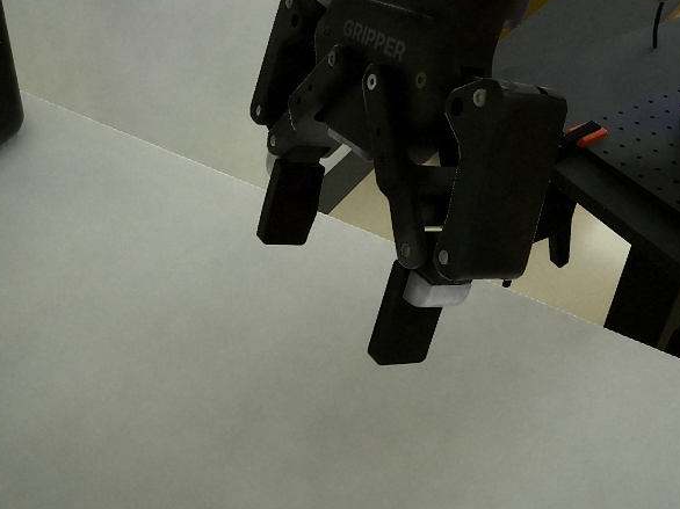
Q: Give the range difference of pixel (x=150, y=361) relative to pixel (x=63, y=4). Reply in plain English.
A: Something like -49.5 cm.
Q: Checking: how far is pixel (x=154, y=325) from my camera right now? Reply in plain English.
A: It's 61.3 cm away.
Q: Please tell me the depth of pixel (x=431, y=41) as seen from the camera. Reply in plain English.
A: About 25.4 cm from the camera.
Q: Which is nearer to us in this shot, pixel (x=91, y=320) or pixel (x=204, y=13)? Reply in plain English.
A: I'd say pixel (x=91, y=320).
